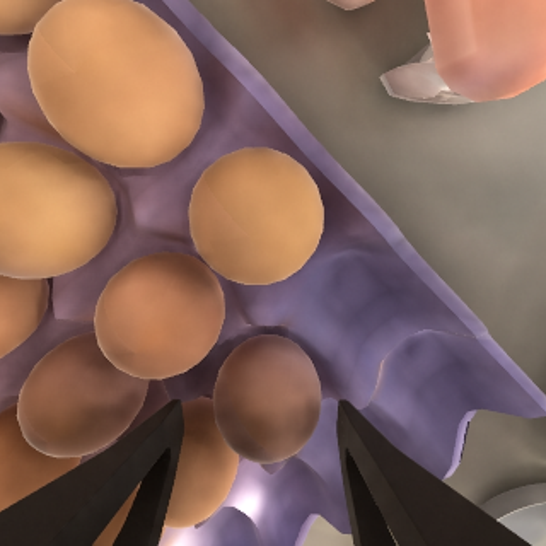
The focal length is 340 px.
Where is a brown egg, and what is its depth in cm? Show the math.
Position in the image: (273, 379)
Edges: (267, 334), (267, 463)
Apparent span = 463 - 334 = 129 px
Physical span ~ 4.4 cm
Depth = focal length * physical span / apparent span = 340 * 4.4 / 129 = 11.6 cm
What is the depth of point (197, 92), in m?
0.092
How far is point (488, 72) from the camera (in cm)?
8.7
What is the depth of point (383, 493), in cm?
7.1
